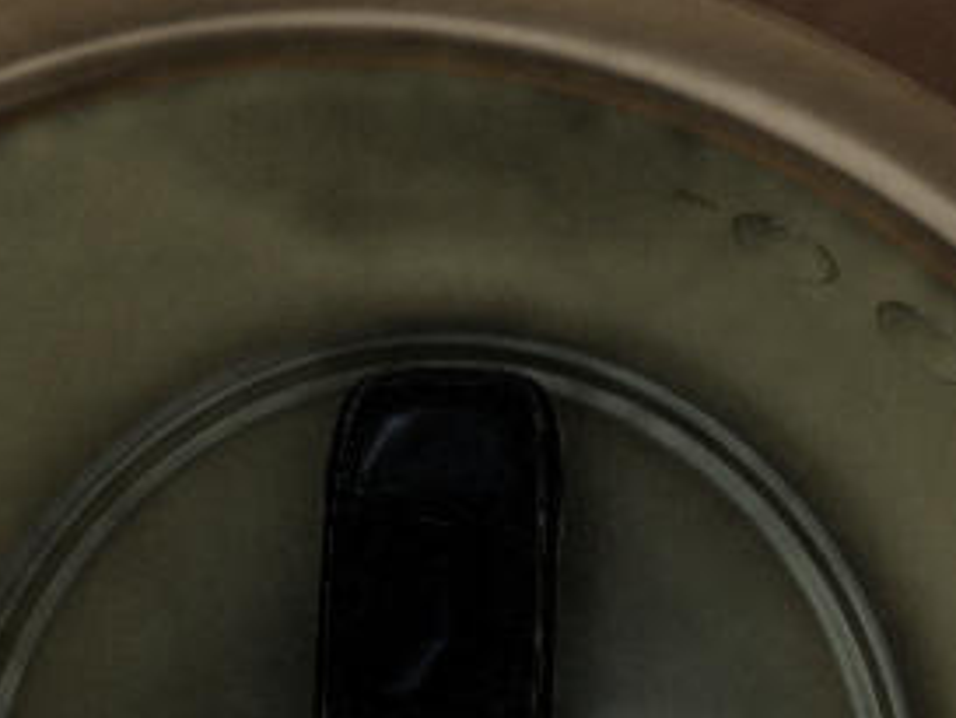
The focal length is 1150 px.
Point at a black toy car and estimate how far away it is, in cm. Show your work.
Location: (460, 516)
Edge pixels: (315, 666), (556, 675)
Span in the image = √((556 − 315)² + (675 − 666)²) = 241 px
Real span ≈ 2.7 cm
Depth = focal length × real span ÷ span in the image = 1150 × 2.7 ÷ 241 = 12.9 cm
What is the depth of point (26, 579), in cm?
14.4
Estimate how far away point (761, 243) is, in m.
0.103
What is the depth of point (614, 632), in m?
0.145
